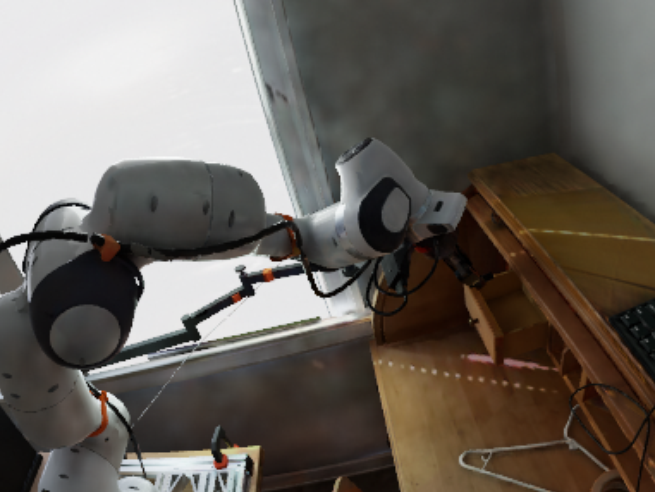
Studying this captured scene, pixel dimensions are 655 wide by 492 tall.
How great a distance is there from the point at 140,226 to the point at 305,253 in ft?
0.980

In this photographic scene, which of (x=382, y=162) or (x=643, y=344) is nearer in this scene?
(x=643, y=344)

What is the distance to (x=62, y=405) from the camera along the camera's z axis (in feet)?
1.376

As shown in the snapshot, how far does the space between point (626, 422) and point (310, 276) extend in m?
0.483

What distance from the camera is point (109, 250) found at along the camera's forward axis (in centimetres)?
35.7

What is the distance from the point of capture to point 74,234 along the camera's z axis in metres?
0.342

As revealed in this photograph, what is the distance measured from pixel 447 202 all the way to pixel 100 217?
479 millimetres

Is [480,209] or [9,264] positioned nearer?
[480,209]

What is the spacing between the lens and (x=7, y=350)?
360mm

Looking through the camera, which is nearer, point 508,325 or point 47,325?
point 47,325

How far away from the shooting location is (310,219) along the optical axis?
0.661 metres

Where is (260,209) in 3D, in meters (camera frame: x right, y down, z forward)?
(-0.072, -0.040, 0.468)

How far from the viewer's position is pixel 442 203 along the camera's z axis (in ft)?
2.129

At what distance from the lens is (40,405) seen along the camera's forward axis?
1.299ft

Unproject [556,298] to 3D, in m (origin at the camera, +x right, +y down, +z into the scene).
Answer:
(0.345, 0.079, 0.598)

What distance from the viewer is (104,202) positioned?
0.379 metres

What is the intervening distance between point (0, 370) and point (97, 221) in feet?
0.649
